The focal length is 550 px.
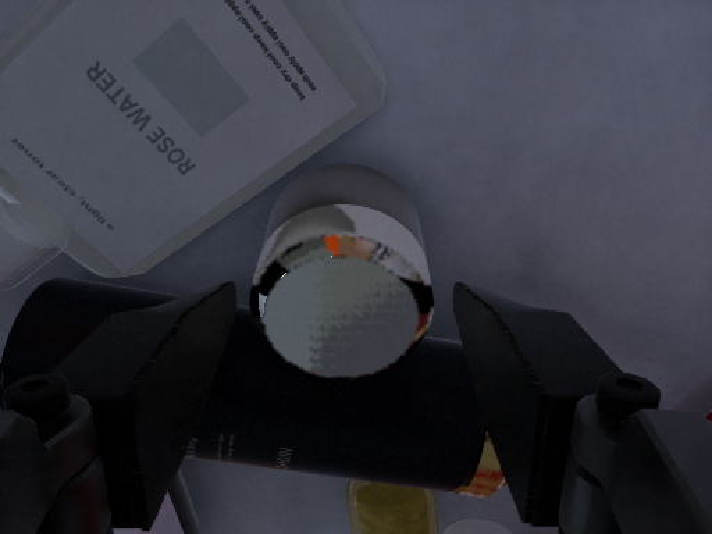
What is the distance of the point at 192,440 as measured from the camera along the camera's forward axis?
13.4cm

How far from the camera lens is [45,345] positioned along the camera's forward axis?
0.128 m

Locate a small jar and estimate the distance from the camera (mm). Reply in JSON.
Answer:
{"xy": [341, 180], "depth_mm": 128}

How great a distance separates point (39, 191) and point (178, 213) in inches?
1.14

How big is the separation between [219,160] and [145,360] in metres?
0.051

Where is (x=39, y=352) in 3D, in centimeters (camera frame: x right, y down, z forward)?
(-7.4, 2.0, 12.8)

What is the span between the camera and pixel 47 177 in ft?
0.376

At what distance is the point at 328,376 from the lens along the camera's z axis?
4.93 inches

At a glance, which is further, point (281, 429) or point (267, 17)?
point (281, 429)

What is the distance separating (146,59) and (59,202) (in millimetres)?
39

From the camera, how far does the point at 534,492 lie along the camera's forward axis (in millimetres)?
72

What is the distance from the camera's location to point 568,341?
0.266ft

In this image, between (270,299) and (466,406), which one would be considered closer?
(270,299)

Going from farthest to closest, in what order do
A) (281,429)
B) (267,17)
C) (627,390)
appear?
1. (281,429)
2. (267,17)
3. (627,390)

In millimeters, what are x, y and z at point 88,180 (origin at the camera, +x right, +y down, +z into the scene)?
(-56, -18, 115)

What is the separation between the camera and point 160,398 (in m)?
0.077

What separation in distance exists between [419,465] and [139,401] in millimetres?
89

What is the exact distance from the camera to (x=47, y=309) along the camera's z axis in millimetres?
132
